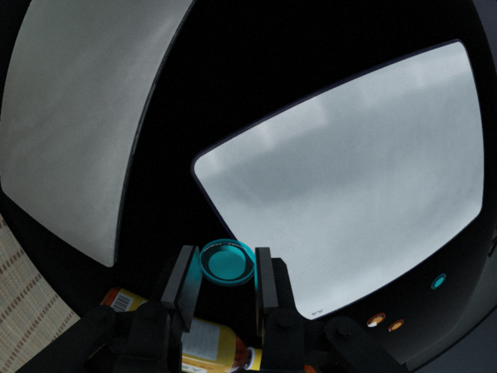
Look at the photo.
Compute the lateral displacement of the whiteboard seen at [358, 183] from the center of the fingertips. Don't use digits.
=> ninety-seven millimetres right
After a 100 millimetres push forward along its pointing axis, is the end effector still shy of the whiteboard seen at [358, 183]? Answer yes or no.
=> no
